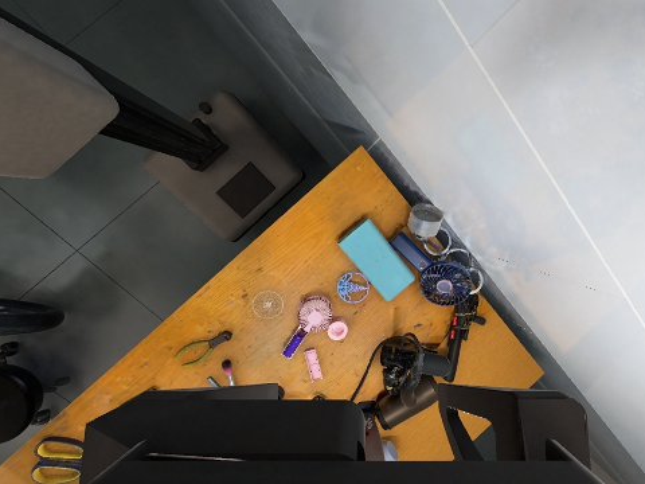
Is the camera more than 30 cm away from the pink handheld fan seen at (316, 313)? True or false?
True.
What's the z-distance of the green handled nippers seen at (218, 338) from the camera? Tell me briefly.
56.3 cm, roughly.
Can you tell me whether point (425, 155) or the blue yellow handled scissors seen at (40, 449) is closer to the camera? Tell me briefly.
Point (425, 155) is closer to the camera.
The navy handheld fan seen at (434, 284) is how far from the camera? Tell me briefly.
Approximately 52.6 cm.
